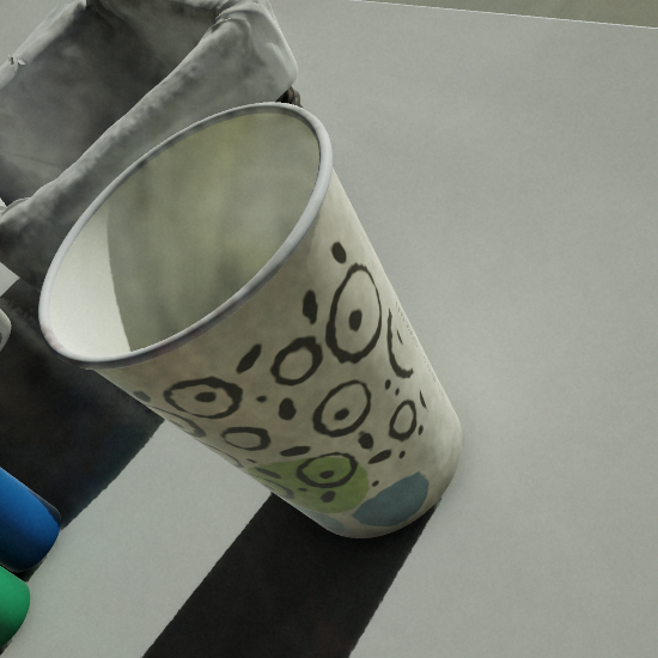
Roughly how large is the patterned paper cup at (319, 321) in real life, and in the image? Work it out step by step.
Actual size ~ 12.1 cm
Endpoints: (107, 186), (452, 406)
Apparent size = sqrt((452 - 107)**2 + (406 - 186)**2) = 409 px
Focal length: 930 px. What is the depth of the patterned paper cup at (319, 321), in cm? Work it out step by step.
Depth = focal length * actual size / apparent size = 930 * 12.1 / 409 = 27.5 cm
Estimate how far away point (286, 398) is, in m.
0.229
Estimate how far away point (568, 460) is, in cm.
26.9
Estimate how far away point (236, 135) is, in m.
0.263
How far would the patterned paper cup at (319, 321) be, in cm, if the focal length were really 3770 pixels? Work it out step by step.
Depth = focal length * actual size / apparent size = 3770 * 12.1 / 409 = 111.5 cm
